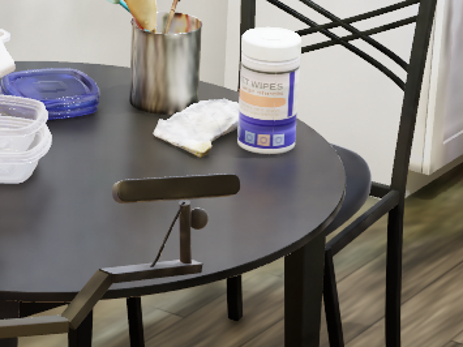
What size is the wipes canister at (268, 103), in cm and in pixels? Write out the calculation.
Physical span ~ 17.4 cm
Opposite edges: (266, 153), (270, 61)
Apparent span = sqrt((270 - 266)**2 + (153 - 61)**2) = 92 px
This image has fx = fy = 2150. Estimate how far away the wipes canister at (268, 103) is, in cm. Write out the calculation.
Distance = focal length * physical span / apparent span = 2150 * 17.4 / 92 = 406.6 cm
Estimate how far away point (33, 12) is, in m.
5.016
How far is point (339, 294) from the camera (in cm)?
514.3
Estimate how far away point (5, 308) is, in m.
3.390
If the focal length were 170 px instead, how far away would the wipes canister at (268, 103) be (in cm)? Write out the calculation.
Distance = focal length * physical span / apparent span = 170 * 17.4 / 92 = 32.2 cm
